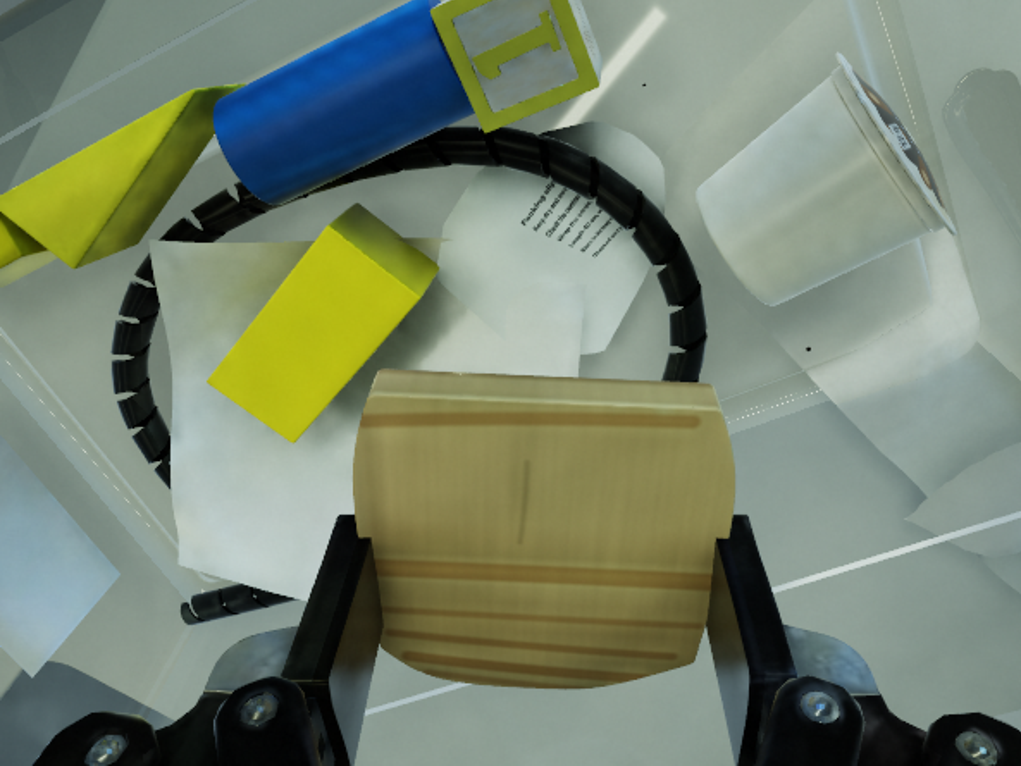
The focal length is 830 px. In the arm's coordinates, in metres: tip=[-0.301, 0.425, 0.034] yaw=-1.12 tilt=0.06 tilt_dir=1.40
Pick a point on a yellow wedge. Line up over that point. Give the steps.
Yellow wedge: at (99, 202)
Spot straight below the gripper: (561, 327)
Offset right in the image ≈ -0.115 m
Offset up in the image ≈ 0.045 m
Image right, in the arm's axes = (cos(yaw), sin(yaw)) = (cos(-1.12), sin(-1.12)) = (0.436, -0.900)
Image up, in the arm's axes = (-sin(yaw), cos(yaw)) = (0.900, 0.436)
Move = offset right · image right + offset up · image up = -0.115 · (0.436, -0.900) + 0.045 · (0.900, 0.436) = (-0.010, 0.123) m
Goal = tip + move = (-0.301, 0.425) + (-0.010, 0.123) = (-0.311, 0.548) m
Length of the move = √((-0.010)² + 0.123²) = 0.123 m
Lined up before the move (within 0.02 m)? 0.123 ≥ 0.02, so no
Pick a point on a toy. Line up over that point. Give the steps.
Toy: at (493, 31)
Spot straight below the gripper: (561, 327)
Offset right in the image ≈ -0.015 m
Offset up in the image ≈ 0.085 m
Image right, in the arm's axes = (cos(yaw), sin(yaw)) = (cos(-1.12), sin(-1.12)) = (0.436, -0.900)
Image up, in the arm's axes = (-sin(yaw), cos(yaw)) = (0.900, 0.436)
Move = offset right · image right + offset up · image up = -0.015 · (0.436, -0.900) + 0.085 · (0.900, 0.436) = (0.070, 0.051) m
Goal = tip + move = (-0.301, 0.425) + (0.070, 0.051) = (-0.231, 0.476) m
Length of the move = √(0.070² + 0.051²) = 0.087 m
Lined up before the move (within 0.02 m)? 0.087 ≥ 0.02, so no
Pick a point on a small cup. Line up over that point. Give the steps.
Small cup: at (810, 162)
Spot straight below the gripper: (561, 327)
Offset right in the image ≈ 0.056 m
Offset up in the image ≈ 0.058 m
Image right, in the arm's axes = (cos(yaw), sin(yaw)) = (cos(-1.12), sin(-1.12)) = (0.436, -0.900)
Image up, in the arm's axes = (-sin(yaw), cos(yaw)) = (0.900, 0.436)
Move = offset right · image right + offset up · image up = 0.056 · (0.436, -0.900) + 0.058 · (0.900, 0.436) = (0.077, -0.025) m
Goal = tip + move = (-0.301, 0.425) + (0.077, -0.025) = (-0.224, 0.400) m
Length of the move = √(0.077² + (-0.025)²) = 0.081 m
Lined up before the move (within 0.02 m)? 0.081 ≥ 0.02, so no
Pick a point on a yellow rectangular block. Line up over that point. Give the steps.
Yellow rectangular block: at (276, 377)
Spot straight below the gripper: (561, 327)
Offset right in the image ≈ -0.078 m
Offset up in the image ≈ -0.005 m
Image right, in the arm's axes = (cos(yaw), sin(yaw)) = (cos(-1.12), sin(-1.12)) = (0.436, -0.900)
Image up, in the arm's axes = (-sin(yaw), cos(yaw)) = (0.900, 0.436)
Move = offset right · image right + offset up · image up = -0.078 · (0.436, -0.900) + (-0.005) · (0.900, 0.436) = (-0.039, 0.068) m
Goal = tip + move = (-0.301, 0.425) + (-0.039, 0.068) = (-0.340, 0.493) m
Length of the move = √((-0.039)² + 0.068²) = 0.078 m
Lined up before the move (within 0.02 m)? 0.078 ≥ 0.02, so no
